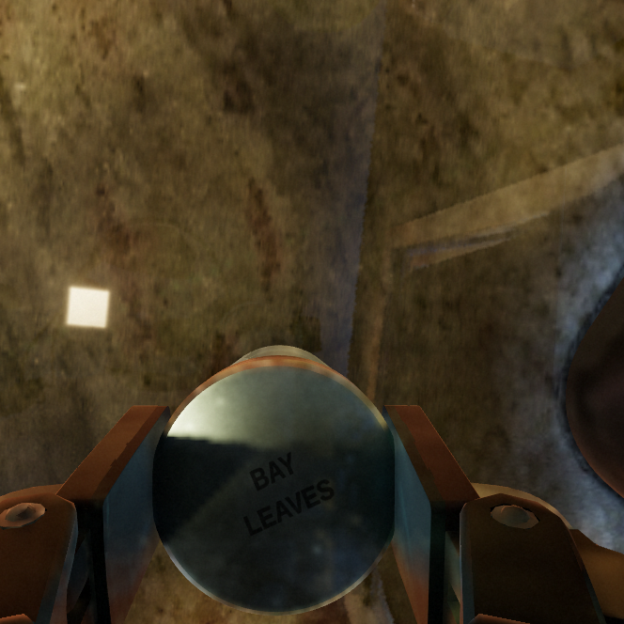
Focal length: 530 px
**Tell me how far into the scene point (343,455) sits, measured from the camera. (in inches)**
I'd estimate 3.6 inches.

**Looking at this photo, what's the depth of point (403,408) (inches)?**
I'd estimate 4.0 inches.

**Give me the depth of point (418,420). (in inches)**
Approximately 3.8 inches.

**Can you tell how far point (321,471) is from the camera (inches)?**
Roughly 3.6 inches from the viewpoint.

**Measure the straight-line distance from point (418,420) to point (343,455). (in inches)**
About 0.6 inches apart.

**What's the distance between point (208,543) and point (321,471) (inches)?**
Close to 0.9 inches.

